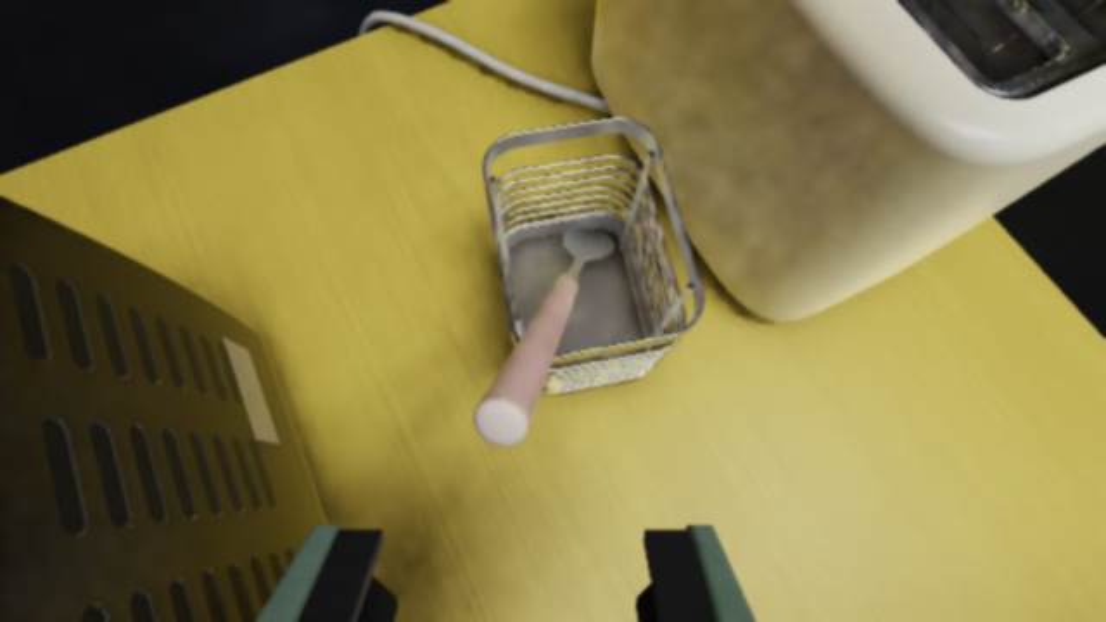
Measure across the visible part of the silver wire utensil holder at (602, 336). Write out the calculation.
Actual size ≈ 12.4 cm
Opposite edges: (571, 124), (621, 384)
Size in pixels = √((621 − 571)² + (384 − 124)²) = 265 px
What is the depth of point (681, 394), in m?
0.285
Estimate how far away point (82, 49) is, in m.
0.426
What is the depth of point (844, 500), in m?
0.268
